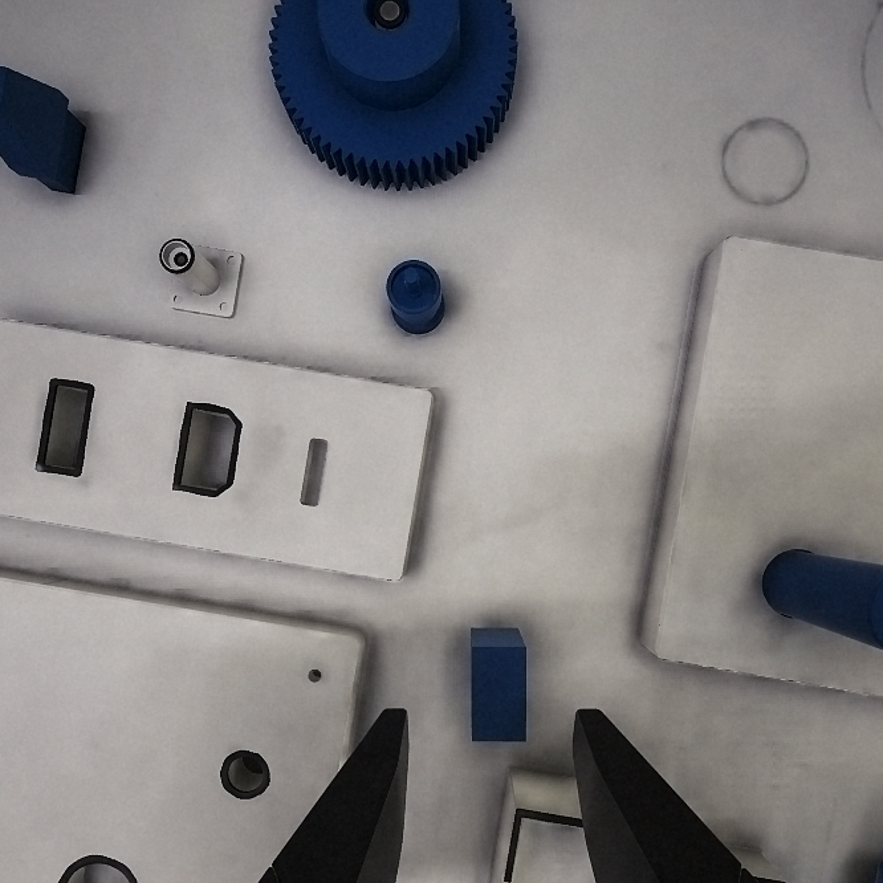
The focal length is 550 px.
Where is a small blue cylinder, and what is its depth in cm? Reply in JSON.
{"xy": [416, 297], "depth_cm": 13.5}
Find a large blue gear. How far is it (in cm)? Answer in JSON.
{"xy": [444, 43], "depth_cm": 12.8}
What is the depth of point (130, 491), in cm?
14.1
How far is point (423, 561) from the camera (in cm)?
14.9
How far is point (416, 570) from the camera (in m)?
0.149
